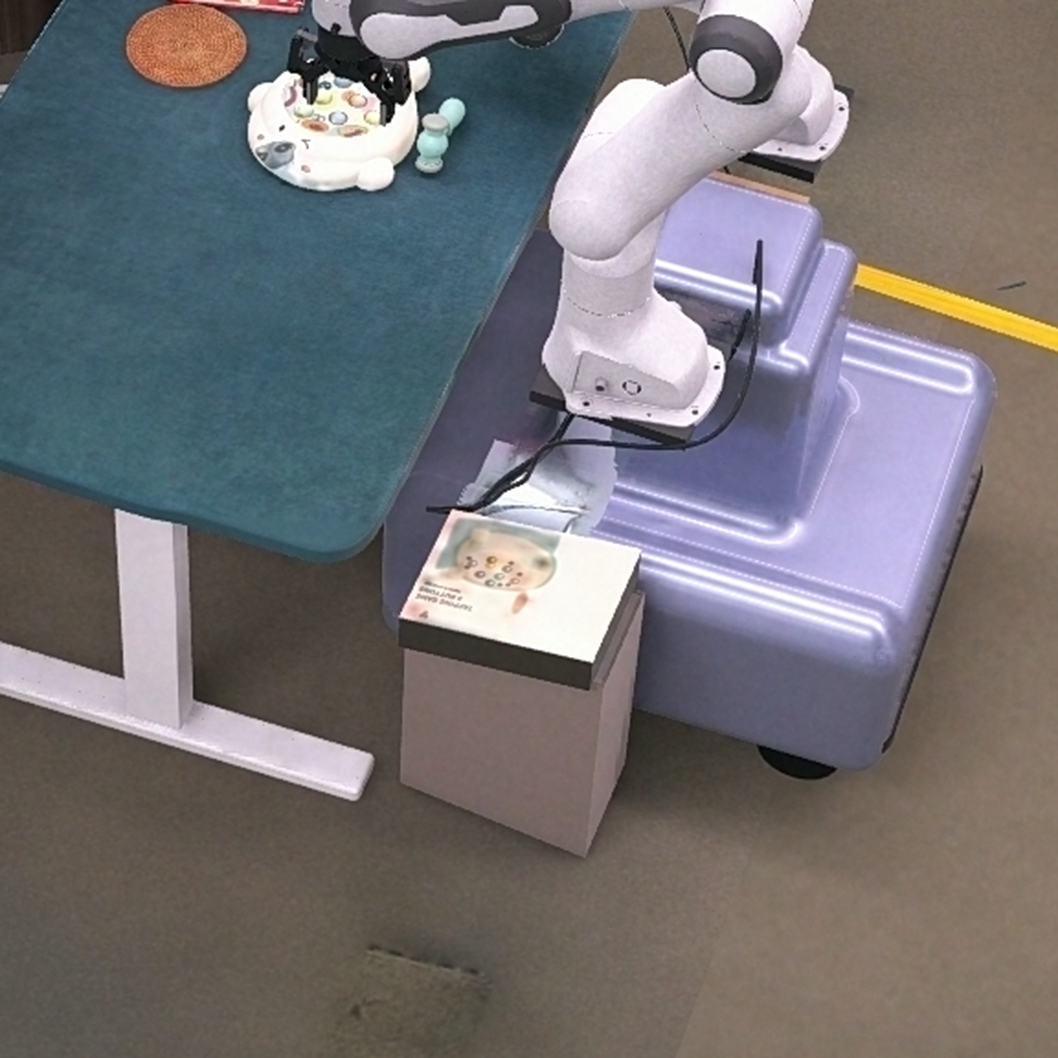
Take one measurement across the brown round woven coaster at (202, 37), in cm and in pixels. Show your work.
Real size ≈ 15.9 cm
Edge pixels: (125, 45), (247, 45)
Size in the image = 247 - 125 = 122 px
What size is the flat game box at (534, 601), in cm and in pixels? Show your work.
Real size ≈ 25.9 cm
Edge pixels: (420, 574), (618, 621)
Size in the image = √((618 - 420)² + (621 - 574)²) = 204 px
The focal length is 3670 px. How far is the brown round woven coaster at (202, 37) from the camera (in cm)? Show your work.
Depth = focal length × real size / size in the image = 3670 × 15.9 / 122 = 478.3 cm
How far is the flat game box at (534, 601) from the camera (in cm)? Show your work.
Depth = focal length × real size / size in the image = 3670 × 25.9 / 204 = 465.9 cm
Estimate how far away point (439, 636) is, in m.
4.63
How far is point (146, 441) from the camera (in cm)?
440.2
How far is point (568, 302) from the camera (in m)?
4.41
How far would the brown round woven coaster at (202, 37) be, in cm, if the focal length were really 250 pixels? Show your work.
Depth = focal length × real size / size in the image = 250 × 15.9 / 122 = 32.6 cm
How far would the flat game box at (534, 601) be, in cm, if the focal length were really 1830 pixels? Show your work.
Depth = focal length × real size / size in the image = 1830 × 25.9 / 204 = 232.3 cm
